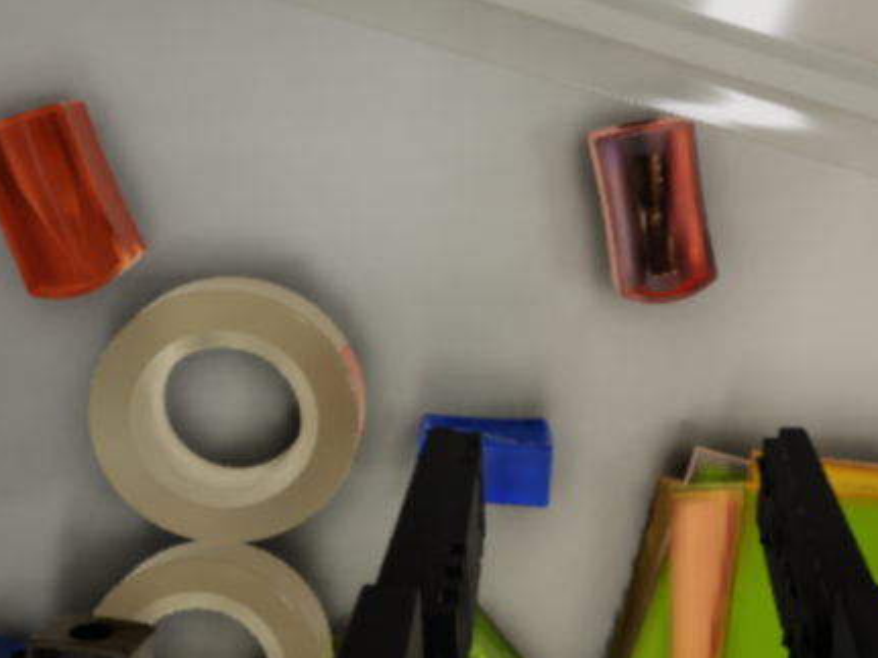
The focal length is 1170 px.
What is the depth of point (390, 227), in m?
0.23
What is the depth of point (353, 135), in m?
0.23
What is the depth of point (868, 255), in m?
0.24
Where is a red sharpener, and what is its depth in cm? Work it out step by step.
Pixel: (23, 184)
Opposite edges: (18, 114), (93, 291)
Size in pixels = √((93 − 18)² + (291 − 114)²) = 192 px
Actual size ≈ 3.4 cm
Distance from the camera = focal length × actual size ÷ size in pixels = 1170 × 3.4 ÷ 192 = 20.7 cm
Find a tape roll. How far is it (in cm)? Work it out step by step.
Pixel: (186, 512)
Opposite edges: (132, 507), (325, 313)
Size in pixels = √((325 − 132)² + (507 − 313)²) = 274 px
Actual size ≈ 5.1 cm
Distance from the camera = focal length × actual size ÷ size in pixels = 1170 × 5.1 ÷ 274 = 21.8 cm
